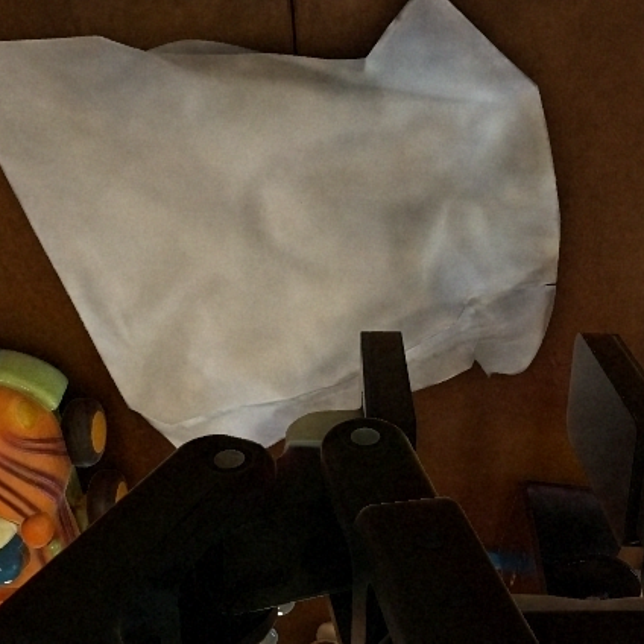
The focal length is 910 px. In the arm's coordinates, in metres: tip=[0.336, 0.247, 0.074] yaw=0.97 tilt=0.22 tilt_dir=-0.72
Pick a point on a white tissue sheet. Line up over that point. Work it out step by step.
White tissue sheet: at (201, 207)
Spot straight below the gripper: (435, 79)
Error right in the image ≈ -0.082 m
Error up in the image ≈ -0.052 m
Image right, in the arm's axes = (cos(yaw), sin(yaw)) = (cos(0.97), sin(0.97)) = (0.565, 0.825)
Image up, in the arm's axes = (-sin(yaw), cos(yaw)) = (-0.825, 0.565)
Move = error right * image right + error up * image up = -0.082 * (0.565, 0.825) + (-0.052) * (-0.825, 0.565) = (-0.003, -0.097) m
Target = tip + move = (0.336, 0.247) + (-0.003, -0.097) = (0.333, 0.150) m
Length of the move = sqrt((-0.003)^2 + (-0.097)^2) = 0.097 m
Lined up before the move (within 0.02 m)? 0.097 >= 0.02, so no
